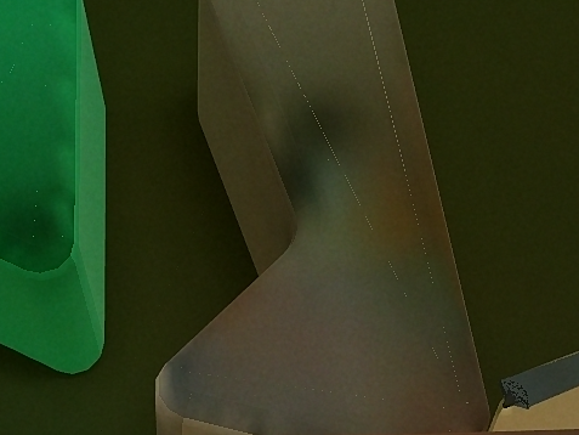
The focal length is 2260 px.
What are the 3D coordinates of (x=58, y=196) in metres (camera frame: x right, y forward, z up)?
(-0.032, 0.312, 0.003)

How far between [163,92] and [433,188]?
2.87 inches

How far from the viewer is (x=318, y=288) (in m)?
0.301

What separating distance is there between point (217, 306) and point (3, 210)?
5.3 centimetres

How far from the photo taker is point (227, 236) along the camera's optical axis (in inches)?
14.08

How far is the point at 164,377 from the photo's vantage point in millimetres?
296

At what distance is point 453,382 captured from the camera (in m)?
0.296

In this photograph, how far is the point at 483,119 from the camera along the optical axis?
14.48 inches

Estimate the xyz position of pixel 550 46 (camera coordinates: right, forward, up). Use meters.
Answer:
(0.043, 0.374, 0.028)

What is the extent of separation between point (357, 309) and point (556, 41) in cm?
9.2

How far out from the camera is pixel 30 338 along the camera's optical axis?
0.336m

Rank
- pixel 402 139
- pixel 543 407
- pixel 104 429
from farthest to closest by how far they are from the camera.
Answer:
pixel 104 429 → pixel 402 139 → pixel 543 407

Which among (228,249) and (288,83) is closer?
(288,83)

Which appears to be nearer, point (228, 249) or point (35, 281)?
point (35, 281)

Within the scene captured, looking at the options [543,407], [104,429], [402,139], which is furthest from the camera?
[104,429]

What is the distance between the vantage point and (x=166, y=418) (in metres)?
0.297

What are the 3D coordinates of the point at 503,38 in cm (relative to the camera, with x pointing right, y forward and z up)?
(3.5, 37.4, 3.0)

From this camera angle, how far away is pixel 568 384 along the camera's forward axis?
0.284 m

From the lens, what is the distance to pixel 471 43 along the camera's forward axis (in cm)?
37.3

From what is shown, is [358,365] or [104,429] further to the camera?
[104,429]

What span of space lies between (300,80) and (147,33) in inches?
2.54

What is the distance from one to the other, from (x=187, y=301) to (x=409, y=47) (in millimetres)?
58

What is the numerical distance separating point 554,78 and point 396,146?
69 millimetres
